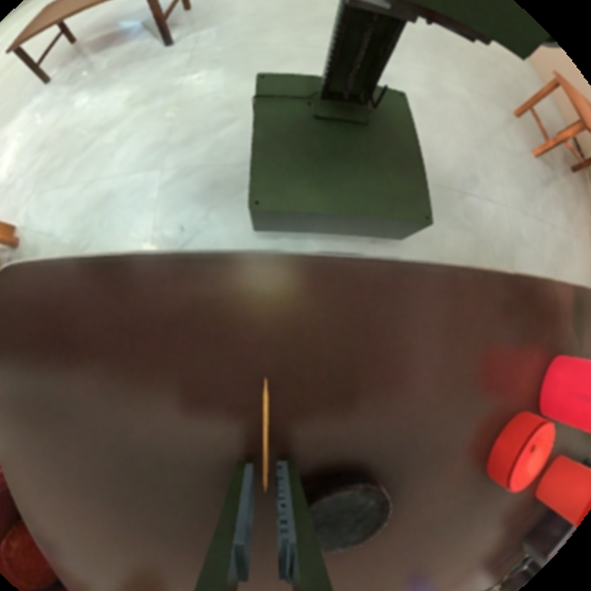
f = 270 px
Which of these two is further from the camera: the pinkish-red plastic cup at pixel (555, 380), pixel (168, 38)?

Pixel (168, 38).

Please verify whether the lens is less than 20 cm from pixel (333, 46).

No.

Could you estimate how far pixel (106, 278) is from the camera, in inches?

3.9 in.

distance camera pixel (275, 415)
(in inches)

4.1 in.

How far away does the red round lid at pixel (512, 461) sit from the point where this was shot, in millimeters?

97 mm.

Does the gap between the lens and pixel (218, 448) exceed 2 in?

Yes.

